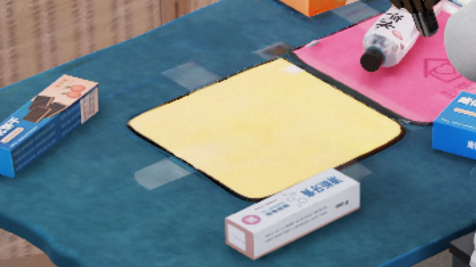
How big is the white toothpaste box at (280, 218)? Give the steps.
Physical size ≈ 19.9 cm
Opposite edges: (228, 244), (356, 182)
Size in the image = √((356 − 228)² + (244 − 182)²) = 142 px
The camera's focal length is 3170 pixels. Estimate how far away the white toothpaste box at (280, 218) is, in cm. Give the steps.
Distance from the camera = focal length × physical size ÷ size in the image = 3170 × 19.9 ÷ 142 = 444.2 cm
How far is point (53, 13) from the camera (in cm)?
515.4
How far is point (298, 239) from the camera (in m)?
4.212
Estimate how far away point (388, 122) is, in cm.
446.7
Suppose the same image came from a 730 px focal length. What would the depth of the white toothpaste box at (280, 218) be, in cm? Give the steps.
Distance from the camera = focal length × physical size ÷ size in the image = 730 × 19.9 ÷ 142 = 102.3 cm
